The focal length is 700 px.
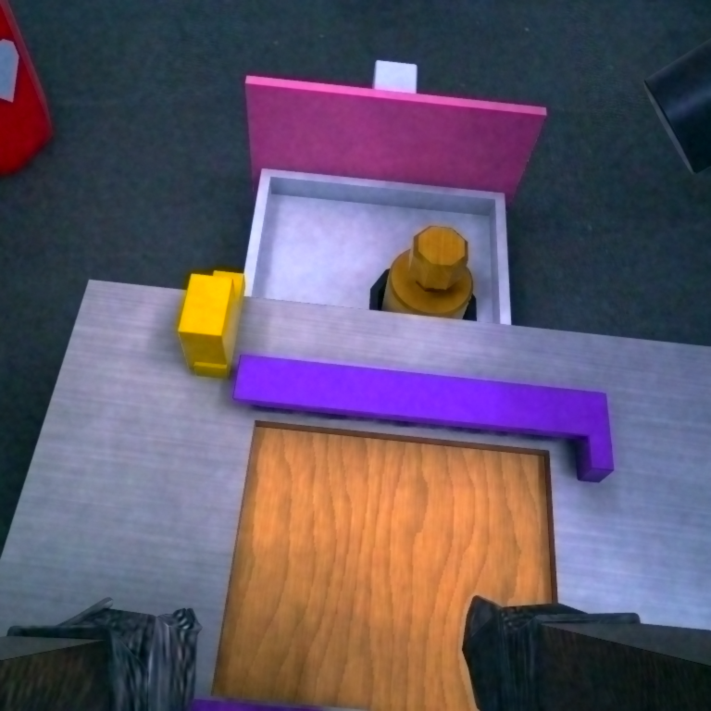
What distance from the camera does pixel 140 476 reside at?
160 mm

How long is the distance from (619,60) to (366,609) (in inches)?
13.97

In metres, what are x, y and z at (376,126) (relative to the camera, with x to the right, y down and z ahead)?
(0.007, -0.082, 0.250)

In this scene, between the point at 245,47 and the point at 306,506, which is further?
the point at 245,47

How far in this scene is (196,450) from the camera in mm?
164

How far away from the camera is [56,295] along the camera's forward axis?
29.1cm

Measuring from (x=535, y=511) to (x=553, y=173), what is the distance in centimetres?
22.6

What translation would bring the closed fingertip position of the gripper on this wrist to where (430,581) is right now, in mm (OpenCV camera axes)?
(20, 8, 51)

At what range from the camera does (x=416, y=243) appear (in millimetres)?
227

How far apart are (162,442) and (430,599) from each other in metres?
0.07

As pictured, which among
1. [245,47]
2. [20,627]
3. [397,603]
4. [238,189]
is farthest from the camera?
[245,47]

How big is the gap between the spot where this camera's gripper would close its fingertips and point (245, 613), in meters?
0.05

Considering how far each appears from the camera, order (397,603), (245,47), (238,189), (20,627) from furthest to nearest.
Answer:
1. (245,47)
2. (238,189)
3. (397,603)
4. (20,627)

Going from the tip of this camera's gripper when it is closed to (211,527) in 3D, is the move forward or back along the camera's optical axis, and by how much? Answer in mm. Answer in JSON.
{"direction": "forward", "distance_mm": 49}

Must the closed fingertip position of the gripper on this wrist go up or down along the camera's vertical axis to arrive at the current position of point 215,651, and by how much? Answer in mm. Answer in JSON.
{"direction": "down", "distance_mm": 18}

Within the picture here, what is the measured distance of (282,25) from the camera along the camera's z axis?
38.3 centimetres

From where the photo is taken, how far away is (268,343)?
17.9 cm

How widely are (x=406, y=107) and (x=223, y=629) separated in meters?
0.18

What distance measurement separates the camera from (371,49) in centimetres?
37.9

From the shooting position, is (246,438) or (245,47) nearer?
(246,438)

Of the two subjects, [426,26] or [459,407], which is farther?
[426,26]

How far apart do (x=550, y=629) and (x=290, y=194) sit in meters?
0.23

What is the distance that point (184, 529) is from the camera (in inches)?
6.10

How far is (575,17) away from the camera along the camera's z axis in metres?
0.41

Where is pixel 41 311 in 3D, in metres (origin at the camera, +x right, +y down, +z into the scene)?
(-0.129, -0.018, 0.287)

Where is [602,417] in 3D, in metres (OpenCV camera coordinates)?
(0.059, 0.015, 0.166)

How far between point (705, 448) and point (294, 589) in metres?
0.11
